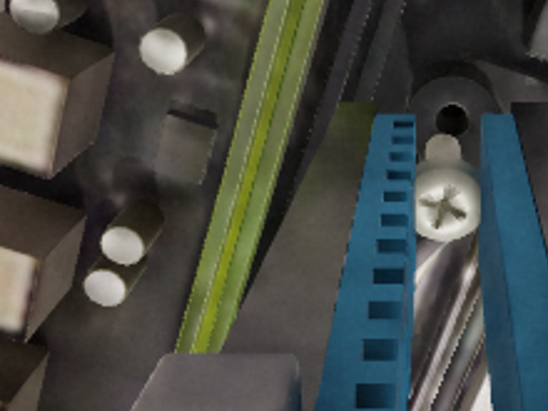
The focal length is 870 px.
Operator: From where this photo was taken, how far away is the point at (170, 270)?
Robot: 138mm or so.
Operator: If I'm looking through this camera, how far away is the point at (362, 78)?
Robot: It's about 113mm away.
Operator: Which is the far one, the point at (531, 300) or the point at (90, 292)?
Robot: The point at (90, 292) is further.
